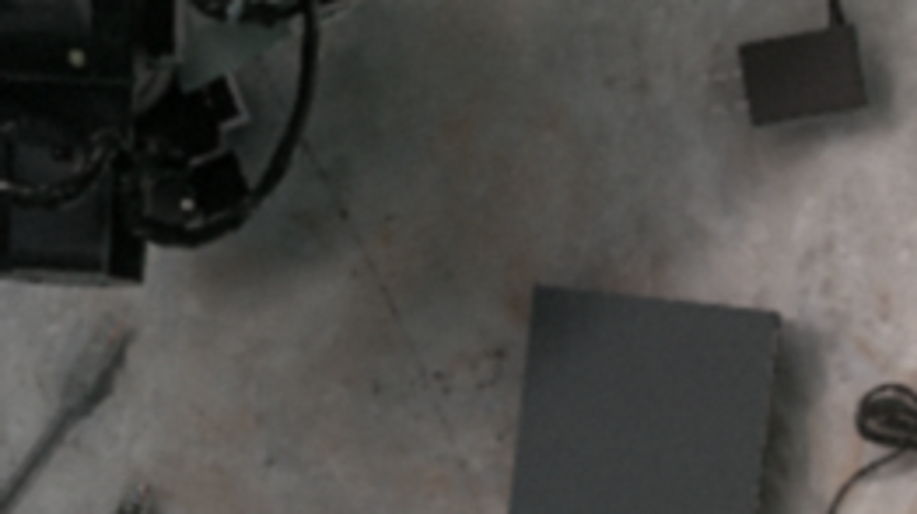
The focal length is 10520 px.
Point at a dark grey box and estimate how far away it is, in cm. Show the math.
Position in the image: (614, 438)
Opposite edges: (511, 476), (758, 504)
Size in pixels = sqrt((758 - 511)^2 + (504 - 476)^2) = 249 px
Physical size ≈ 10.1 cm
Distance = focal length * physical size / size in pixels = 10520 * 10.1 / 249 = 426.7 cm
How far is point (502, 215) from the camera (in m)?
4.314
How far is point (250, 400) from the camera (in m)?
4.314
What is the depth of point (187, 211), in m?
4.237
